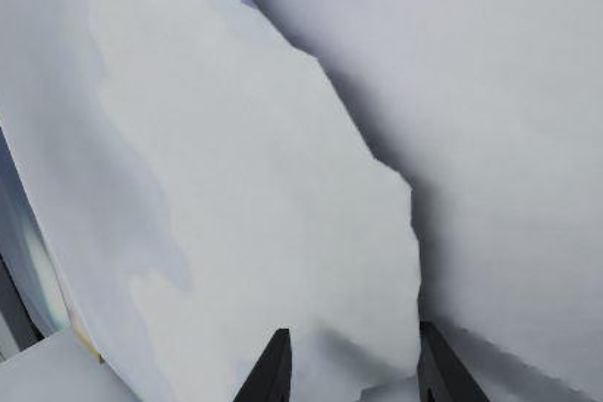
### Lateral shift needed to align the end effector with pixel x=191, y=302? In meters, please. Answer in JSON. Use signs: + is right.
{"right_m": -0.068}

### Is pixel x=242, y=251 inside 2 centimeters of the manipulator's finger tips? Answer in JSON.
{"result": false}

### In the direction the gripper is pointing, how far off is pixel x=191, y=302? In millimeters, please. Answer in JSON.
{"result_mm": 48}

